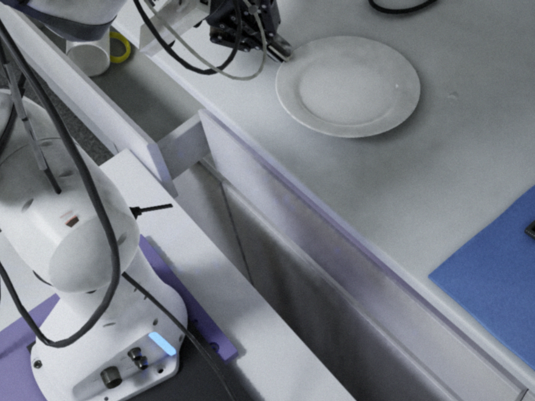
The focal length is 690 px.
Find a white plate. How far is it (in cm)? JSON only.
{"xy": [315, 89], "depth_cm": 92.4}
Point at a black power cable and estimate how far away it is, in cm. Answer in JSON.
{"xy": [416, 7], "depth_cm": 98.2}
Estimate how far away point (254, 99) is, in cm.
95.8
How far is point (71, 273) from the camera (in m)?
0.595
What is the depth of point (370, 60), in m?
0.944
